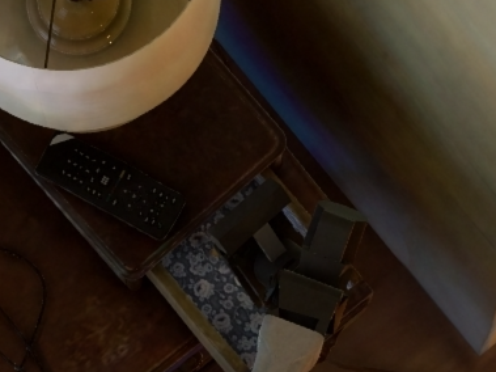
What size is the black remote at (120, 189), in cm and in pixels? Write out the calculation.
True size ≈ 16.1 cm
Endpoints: (45, 149), (175, 219)
Apparent size = sqrt((175 - 45)^2 + (219 - 149)^2) = 148 px
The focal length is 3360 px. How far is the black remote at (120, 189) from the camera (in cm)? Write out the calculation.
Distance from the camera = focal length * true size / apparent size = 3360 * 16.1 / 148 = 365.5 cm
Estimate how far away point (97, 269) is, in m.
3.804
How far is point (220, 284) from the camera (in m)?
3.775
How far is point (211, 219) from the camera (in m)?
3.784
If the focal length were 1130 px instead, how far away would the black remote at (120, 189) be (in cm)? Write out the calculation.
Distance from the camera = focal length * true size / apparent size = 1130 * 16.1 / 148 = 122.9 cm
